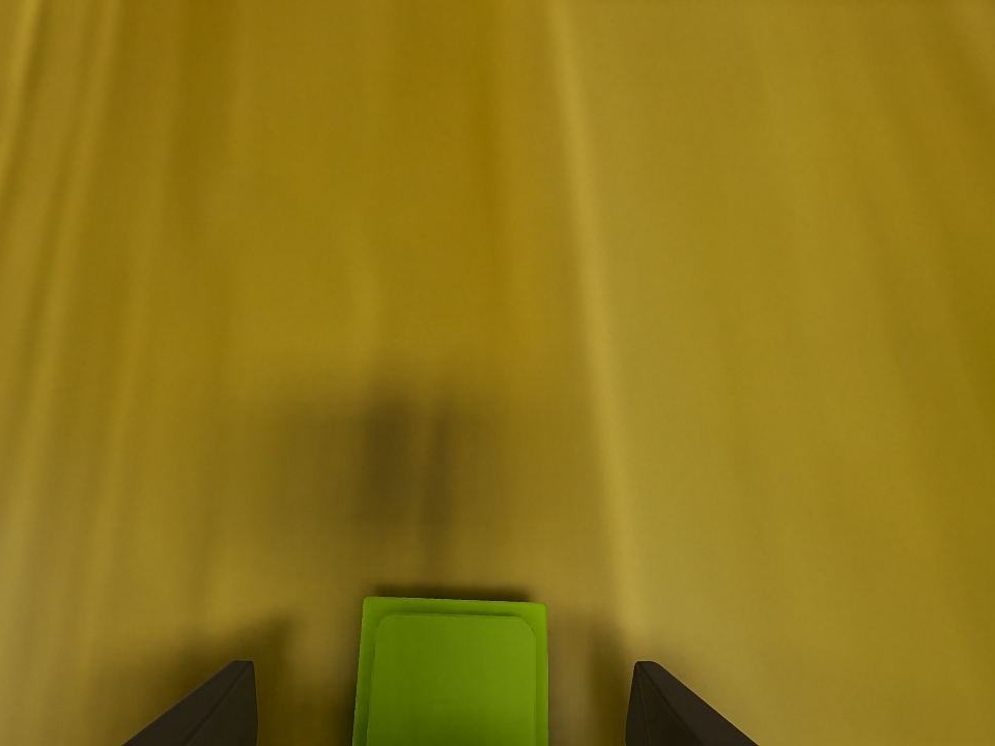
gripper advance to level with pixel (22,280) (cm): 8.0
pixel (22,280) offset from gripper (L/R) (cm; count right as positive): -9.7
gripper translation to pixel (660,298) (cm; positive means right and down and forward): 4.9, -4.0, 8.0
pixel (22,280) vertical offset from gripper line, gripper frame (cm; use signs: + is down): -4.5
